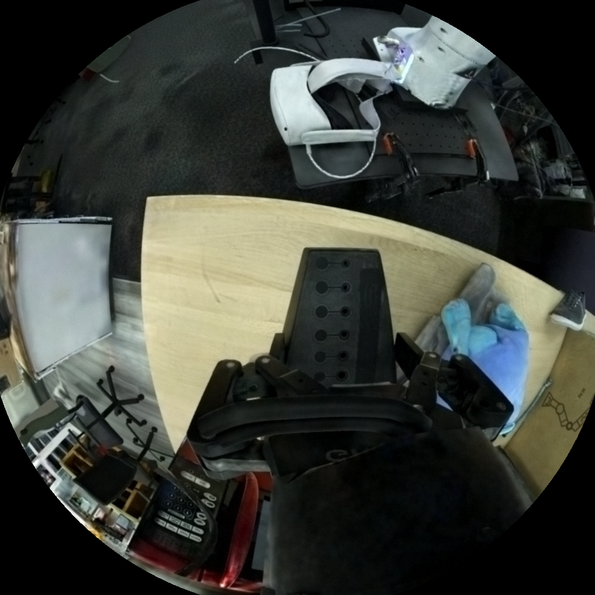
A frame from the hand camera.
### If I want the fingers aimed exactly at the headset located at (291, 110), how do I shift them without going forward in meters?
left 0.046 m / up 0.274 m

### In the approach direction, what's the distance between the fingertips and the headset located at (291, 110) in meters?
0.134 m

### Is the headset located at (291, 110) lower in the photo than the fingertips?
no

